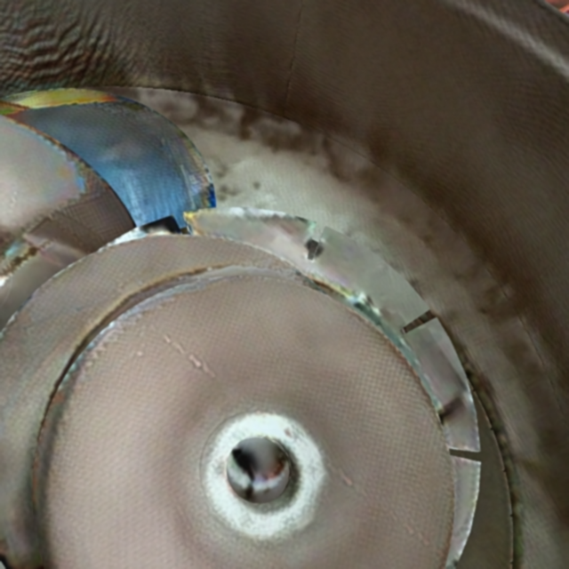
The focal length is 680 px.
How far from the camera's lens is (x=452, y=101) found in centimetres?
19.6

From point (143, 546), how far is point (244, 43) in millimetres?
155

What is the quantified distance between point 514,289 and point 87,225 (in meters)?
0.132

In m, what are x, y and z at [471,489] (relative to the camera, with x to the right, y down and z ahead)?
(0.050, 0.054, 0.180)

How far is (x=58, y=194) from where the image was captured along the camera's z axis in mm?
190

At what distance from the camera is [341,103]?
0.743 feet

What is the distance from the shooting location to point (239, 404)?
6.66 inches

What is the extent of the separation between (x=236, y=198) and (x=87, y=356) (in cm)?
9.0

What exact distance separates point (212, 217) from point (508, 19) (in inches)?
3.64

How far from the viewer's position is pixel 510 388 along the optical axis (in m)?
0.212

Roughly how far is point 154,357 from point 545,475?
0.394 feet

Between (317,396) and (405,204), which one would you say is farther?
(405,204)

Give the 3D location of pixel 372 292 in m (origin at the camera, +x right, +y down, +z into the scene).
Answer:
(0.025, 0.002, 0.197)

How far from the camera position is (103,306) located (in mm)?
173

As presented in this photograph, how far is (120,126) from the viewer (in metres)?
0.231

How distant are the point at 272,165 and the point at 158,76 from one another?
51mm

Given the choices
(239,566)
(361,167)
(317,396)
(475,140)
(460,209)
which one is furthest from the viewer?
(361,167)

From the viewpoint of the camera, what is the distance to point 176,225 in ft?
0.624

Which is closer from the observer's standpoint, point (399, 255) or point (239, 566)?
point (239, 566)

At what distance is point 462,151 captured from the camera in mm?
205

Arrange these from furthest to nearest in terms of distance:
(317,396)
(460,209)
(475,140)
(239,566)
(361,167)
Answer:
(361,167), (460,209), (475,140), (317,396), (239,566)

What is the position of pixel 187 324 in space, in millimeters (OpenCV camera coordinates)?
(-25, 10, 174)

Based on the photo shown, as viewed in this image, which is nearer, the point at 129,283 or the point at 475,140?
the point at 129,283
